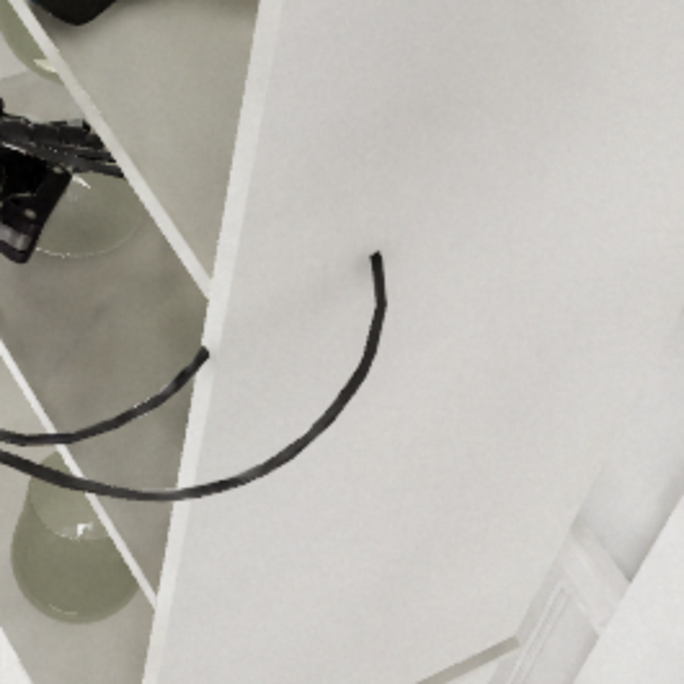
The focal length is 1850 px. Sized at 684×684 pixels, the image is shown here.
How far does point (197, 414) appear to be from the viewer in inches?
30.62

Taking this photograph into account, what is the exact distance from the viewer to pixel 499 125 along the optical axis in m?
0.719

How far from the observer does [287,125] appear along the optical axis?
64.6 cm

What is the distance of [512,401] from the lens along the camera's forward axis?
3.035 ft

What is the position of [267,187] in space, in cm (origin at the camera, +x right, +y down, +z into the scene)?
(-2.6, -5.5, 66.8)

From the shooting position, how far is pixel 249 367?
75.8cm

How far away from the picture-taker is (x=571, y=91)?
72.9 cm

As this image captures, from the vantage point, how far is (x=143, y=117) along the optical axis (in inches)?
30.07

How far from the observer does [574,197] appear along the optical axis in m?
0.796

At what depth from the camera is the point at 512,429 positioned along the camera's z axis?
953 millimetres
